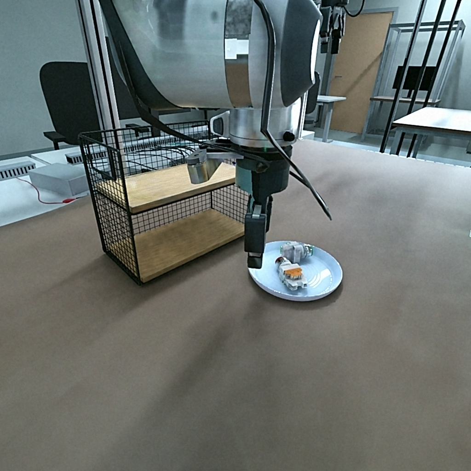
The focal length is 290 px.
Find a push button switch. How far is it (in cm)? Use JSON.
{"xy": [288, 270], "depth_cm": 53.6}
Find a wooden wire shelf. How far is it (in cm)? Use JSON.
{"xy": [201, 240], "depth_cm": 64.8}
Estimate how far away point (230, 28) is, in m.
0.215
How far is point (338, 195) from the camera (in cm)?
96.5
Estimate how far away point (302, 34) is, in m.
0.216
